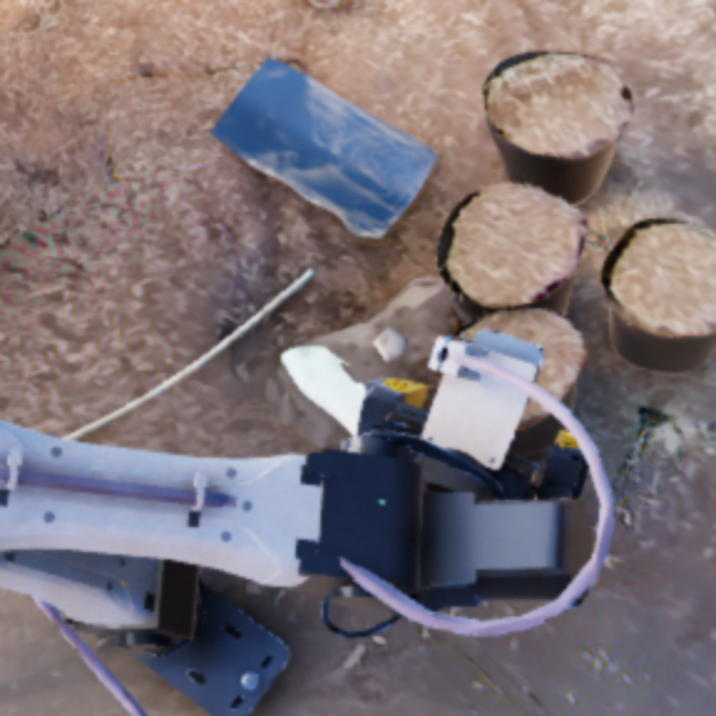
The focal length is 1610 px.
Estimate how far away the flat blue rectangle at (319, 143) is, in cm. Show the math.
True size ≈ 16.6 cm
Edges: (241, 90), (409, 203)
Apparent size = √((409 − 241)² + (203 − 90)²) = 202 px
Depth = focal length × true size / apparent size = 1610 × 16.6 / 202 = 132.3 cm
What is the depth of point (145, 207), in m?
1.270
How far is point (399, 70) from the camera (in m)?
1.291
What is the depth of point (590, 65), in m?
1.198
